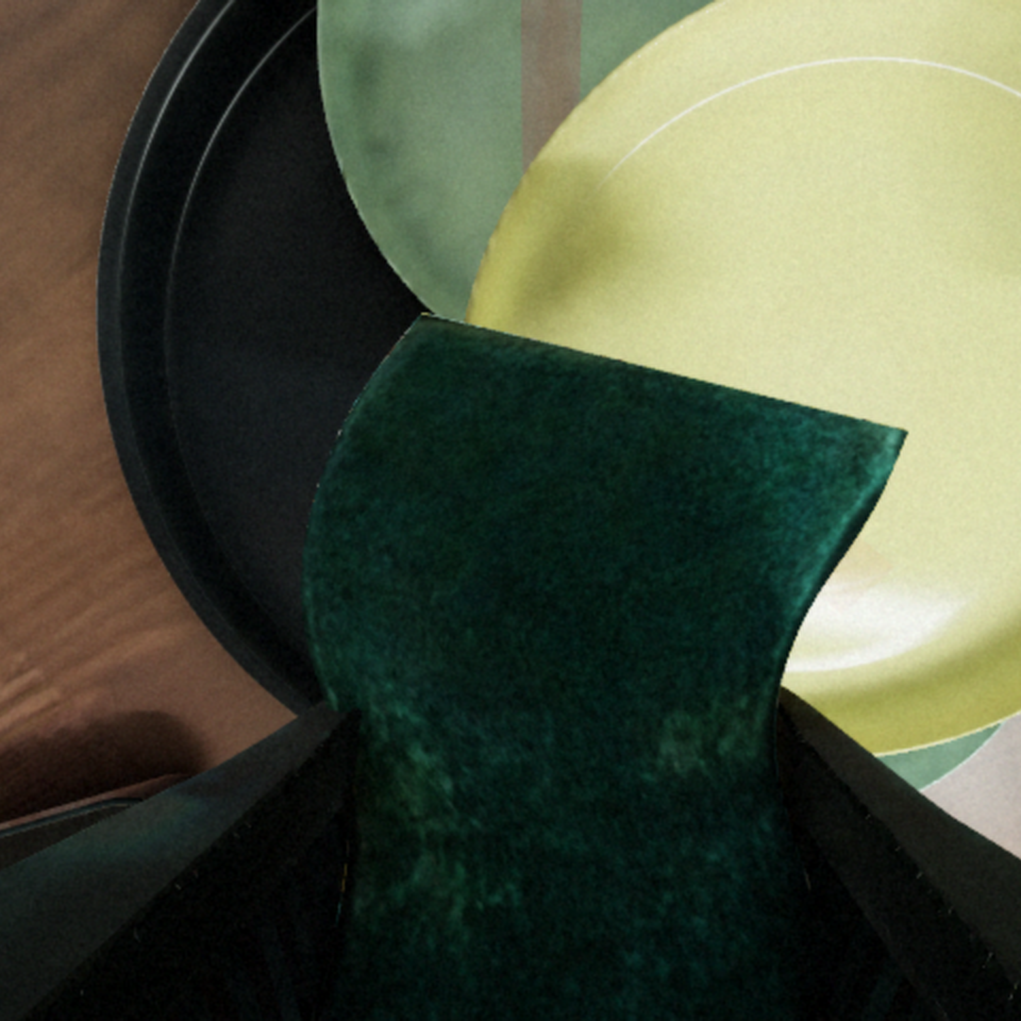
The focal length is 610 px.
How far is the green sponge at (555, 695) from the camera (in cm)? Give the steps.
True size ~ 5.7 cm
Endpoints: (310, 655), (776, 732)
Size in the image = sqrt((776 - 310)**2 + (732 - 655)**2) = 472 px
Distance = focal length * true size / size in the image = 610 * 5.7 / 472 = 7.4 cm
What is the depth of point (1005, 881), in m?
0.05
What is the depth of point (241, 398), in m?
0.25
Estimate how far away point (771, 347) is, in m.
0.16
